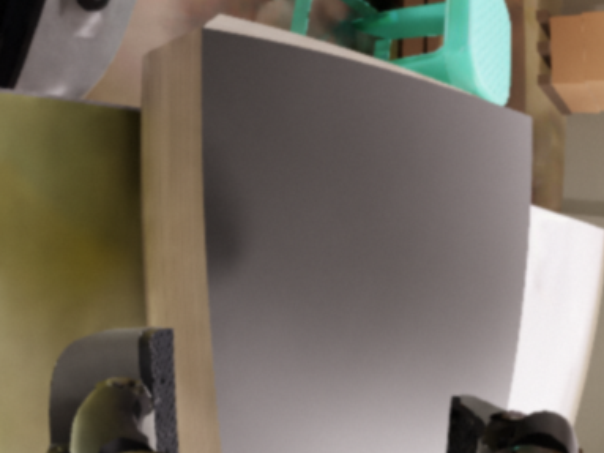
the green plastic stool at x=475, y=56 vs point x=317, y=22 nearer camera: the green plastic stool at x=475, y=56
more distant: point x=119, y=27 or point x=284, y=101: point x=119, y=27
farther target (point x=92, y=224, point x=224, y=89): point x=92, y=224
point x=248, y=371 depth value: 11.9 cm
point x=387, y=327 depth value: 16.6 cm
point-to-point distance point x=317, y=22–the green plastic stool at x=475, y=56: 60.7 cm
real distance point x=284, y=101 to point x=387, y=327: 9.1 cm
